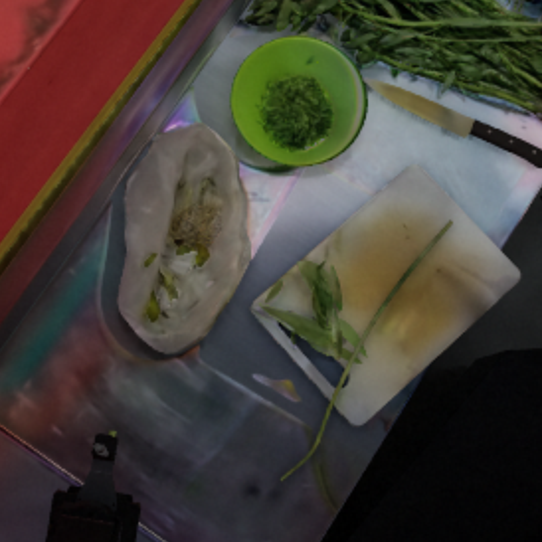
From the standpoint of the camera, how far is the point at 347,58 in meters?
1.304

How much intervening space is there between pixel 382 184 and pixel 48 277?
0.466 m

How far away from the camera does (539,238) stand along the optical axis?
2.232m

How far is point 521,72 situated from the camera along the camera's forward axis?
134.9cm

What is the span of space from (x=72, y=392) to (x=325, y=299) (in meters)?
0.350

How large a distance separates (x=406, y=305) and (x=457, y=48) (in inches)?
14.46

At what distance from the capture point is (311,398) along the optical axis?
127.8 centimetres

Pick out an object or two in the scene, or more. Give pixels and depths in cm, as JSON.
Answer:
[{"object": "open plastic bag", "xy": [163, 275], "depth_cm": 127.3}, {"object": "cutting board", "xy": [384, 230], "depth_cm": 131.6}, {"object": "lime green bowl", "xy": [335, 76], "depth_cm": 132.7}, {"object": "kitchen knife", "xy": [418, 101], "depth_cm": 135.1}]

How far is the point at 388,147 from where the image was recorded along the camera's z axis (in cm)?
134.6

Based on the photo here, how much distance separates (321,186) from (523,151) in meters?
0.277

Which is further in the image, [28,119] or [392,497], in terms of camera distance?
[392,497]

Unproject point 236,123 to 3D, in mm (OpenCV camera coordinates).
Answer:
(-45, -194, 1276)

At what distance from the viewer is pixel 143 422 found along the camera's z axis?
4.117ft

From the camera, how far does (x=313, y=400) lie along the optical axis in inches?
50.31

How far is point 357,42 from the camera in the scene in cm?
135.9

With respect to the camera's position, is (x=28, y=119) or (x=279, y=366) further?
(x=279, y=366)

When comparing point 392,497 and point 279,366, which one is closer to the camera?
point 279,366

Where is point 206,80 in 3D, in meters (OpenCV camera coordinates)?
(-0.089, -0.265, 1.342)
